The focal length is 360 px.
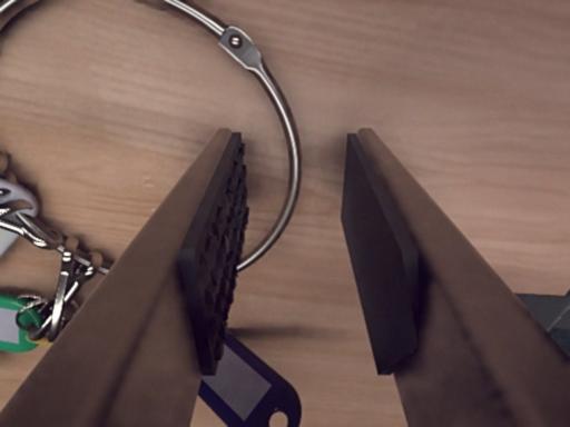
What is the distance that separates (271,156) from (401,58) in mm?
41

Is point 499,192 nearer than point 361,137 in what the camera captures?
No

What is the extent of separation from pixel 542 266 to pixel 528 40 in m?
0.073

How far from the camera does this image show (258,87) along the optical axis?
9.0 cm

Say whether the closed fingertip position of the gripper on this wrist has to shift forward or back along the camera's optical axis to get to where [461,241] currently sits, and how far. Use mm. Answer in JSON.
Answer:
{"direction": "back", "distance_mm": 49}

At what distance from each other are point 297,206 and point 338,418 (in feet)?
0.366

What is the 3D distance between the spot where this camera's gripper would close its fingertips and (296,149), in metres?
0.007

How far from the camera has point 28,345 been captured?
0.123 meters

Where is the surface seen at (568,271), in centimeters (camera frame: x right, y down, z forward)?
(9.4, 1.9, 11.9)

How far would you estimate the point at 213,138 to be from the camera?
0.260ft

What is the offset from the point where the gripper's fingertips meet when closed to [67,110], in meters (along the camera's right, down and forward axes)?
(-0.059, -0.017, 0.000)

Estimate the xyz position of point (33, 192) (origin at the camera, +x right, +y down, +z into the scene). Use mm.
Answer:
(-74, -6, 105)

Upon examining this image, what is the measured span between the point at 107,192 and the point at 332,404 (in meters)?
0.126

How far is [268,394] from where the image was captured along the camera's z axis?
114mm

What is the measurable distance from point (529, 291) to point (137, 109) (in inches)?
5.42

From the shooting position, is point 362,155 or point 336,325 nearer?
point 362,155

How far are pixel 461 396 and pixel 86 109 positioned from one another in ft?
0.330

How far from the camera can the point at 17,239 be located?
0.113 meters

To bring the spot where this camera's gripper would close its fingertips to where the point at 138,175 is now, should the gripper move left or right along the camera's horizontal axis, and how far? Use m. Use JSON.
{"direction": "left", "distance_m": 0.044}

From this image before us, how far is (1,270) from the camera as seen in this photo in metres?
0.120

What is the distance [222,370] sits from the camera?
12.2cm

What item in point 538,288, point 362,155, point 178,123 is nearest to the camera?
point 362,155

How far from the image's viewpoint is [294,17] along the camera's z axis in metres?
0.082

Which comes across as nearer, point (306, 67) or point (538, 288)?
point (306, 67)

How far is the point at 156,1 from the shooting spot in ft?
0.254

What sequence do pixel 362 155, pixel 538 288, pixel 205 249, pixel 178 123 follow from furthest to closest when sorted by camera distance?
pixel 538 288 → pixel 178 123 → pixel 362 155 → pixel 205 249

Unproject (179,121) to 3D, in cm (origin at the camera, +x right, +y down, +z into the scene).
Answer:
(-2.8, -2.4, 9.4)
